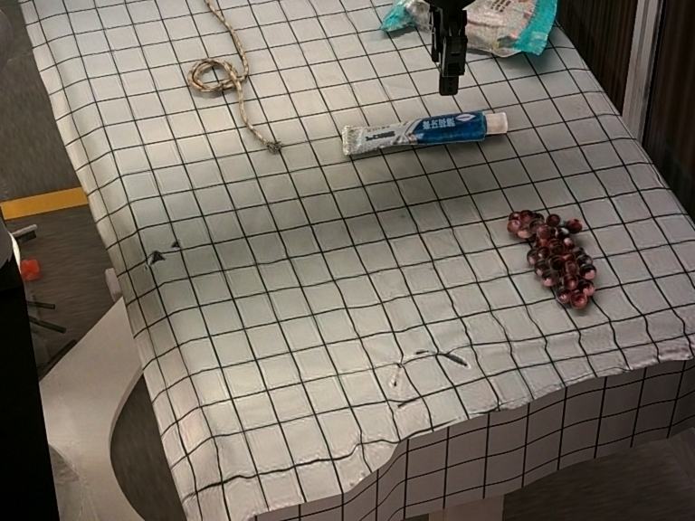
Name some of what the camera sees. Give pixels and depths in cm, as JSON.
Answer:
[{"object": "rope", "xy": [209, 61], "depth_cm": 241.2}]

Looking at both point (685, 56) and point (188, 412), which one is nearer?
point (188, 412)

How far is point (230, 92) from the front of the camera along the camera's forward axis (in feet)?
7.824

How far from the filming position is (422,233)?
86.51 inches

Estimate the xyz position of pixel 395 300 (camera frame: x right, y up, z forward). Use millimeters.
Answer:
(52, -44, 2118)

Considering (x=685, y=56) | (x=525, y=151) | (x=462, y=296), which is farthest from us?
(x=685, y=56)

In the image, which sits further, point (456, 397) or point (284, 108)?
point (284, 108)

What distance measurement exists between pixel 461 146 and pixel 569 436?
408mm

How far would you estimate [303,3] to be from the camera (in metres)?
2.523

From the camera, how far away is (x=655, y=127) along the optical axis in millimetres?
2626

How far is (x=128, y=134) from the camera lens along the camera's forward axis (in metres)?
2.325

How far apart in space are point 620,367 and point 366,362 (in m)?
0.270

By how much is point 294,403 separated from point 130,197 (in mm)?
380

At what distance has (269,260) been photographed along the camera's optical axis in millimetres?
2163

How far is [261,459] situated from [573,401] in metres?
0.346

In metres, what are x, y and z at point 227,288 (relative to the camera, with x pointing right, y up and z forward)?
(-0.132, -0.030, 2.131)

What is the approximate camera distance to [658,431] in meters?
2.144

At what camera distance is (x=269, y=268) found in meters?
2.155
